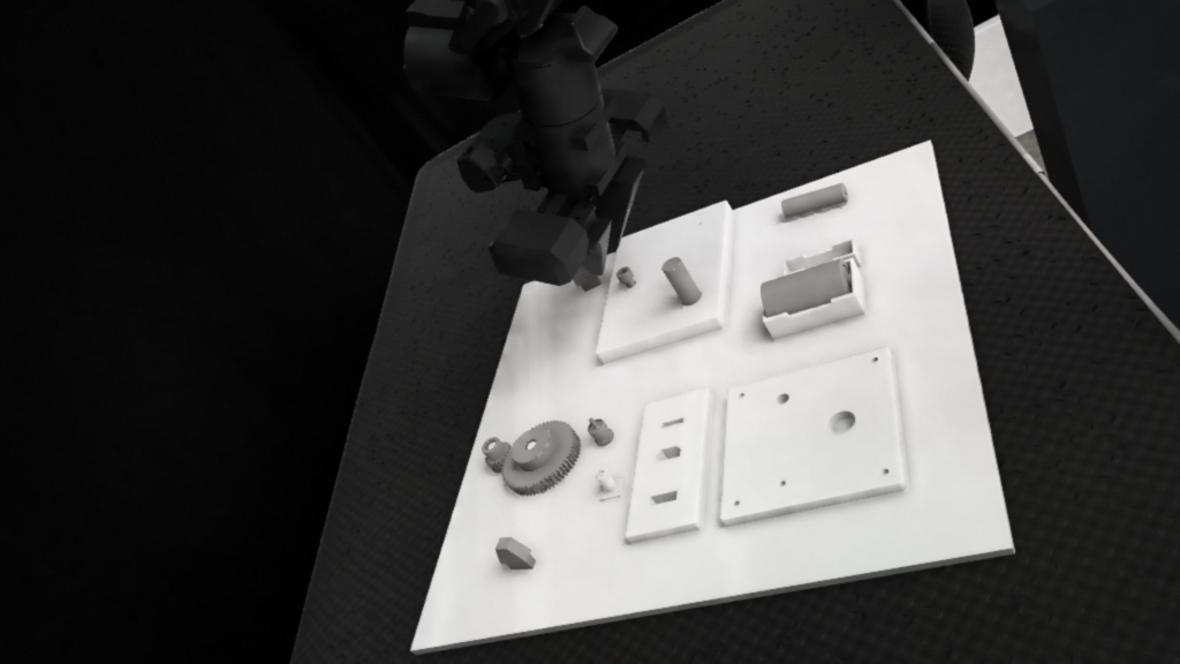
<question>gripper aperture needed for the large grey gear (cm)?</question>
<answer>6</answer>
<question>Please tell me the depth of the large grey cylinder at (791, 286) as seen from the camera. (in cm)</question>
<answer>67</answer>
